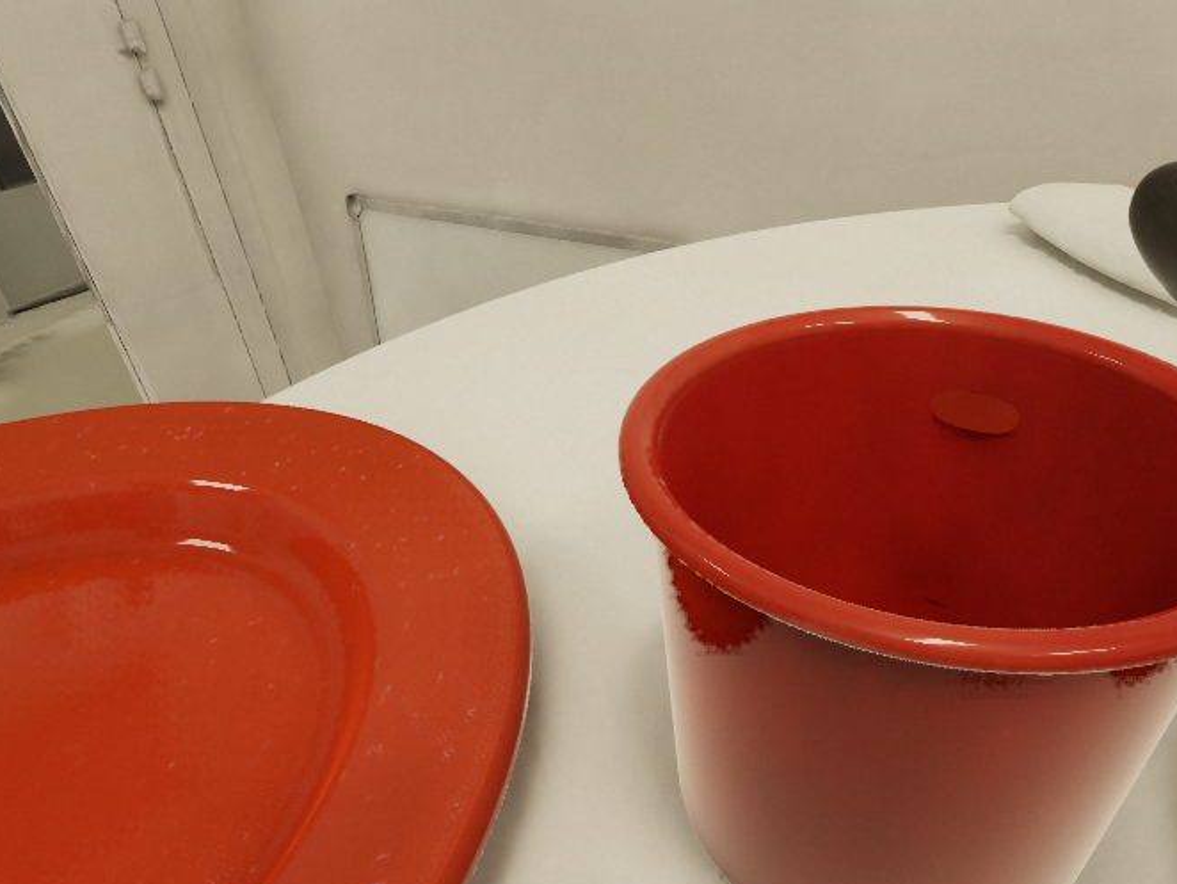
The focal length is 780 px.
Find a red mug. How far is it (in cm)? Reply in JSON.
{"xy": [857, 545], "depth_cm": 17.6}
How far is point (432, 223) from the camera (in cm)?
110.0
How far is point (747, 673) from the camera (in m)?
0.101
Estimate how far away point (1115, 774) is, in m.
0.101
